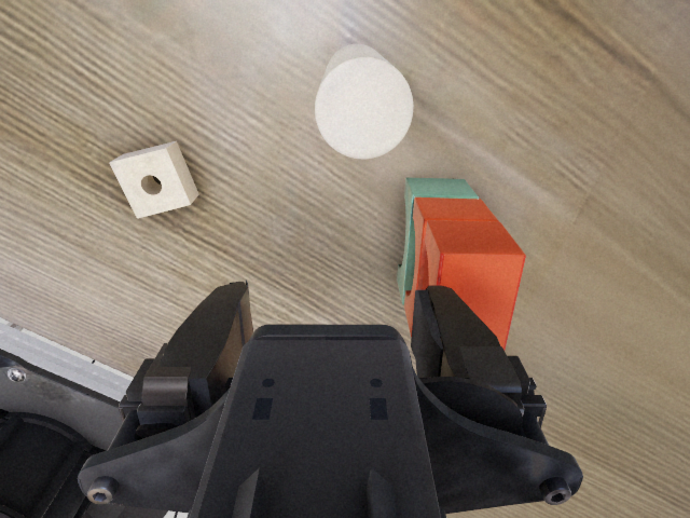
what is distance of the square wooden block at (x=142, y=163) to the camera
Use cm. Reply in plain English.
Relative to the camera, the square wooden block at (x=142, y=163) sits at a depth of 21.9 centimeters.
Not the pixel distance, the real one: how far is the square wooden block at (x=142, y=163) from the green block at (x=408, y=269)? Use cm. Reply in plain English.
The distance from the square wooden block at (x=142, y=163) to the green block at (x=408, y=269) is 13.6 centimeters.
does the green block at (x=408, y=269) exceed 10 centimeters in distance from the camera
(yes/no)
yes
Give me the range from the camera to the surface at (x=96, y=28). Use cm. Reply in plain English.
The surface at (x=96, y=28) is at a depth of 20.7 centimeters.
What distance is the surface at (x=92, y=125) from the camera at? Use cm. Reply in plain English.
The depth at the surface at (x=92, y=125) is 22.6 centimeters.
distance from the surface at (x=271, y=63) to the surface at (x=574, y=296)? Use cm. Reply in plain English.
Straight-line distance, the surface at (x=271, y=63) to the surface at (x=574, y=296): 20.8 centimeters.
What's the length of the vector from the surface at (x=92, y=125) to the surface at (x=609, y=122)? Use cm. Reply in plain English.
Measured in 3D, the distance from the surface at (x=92, y=125) to the surface at (x=609, y=122) is 25.0 centimeters.
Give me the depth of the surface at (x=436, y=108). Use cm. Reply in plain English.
From the viewpoint of this photo, the surface at (x=436, y=108) is 22.3 centimeters away.
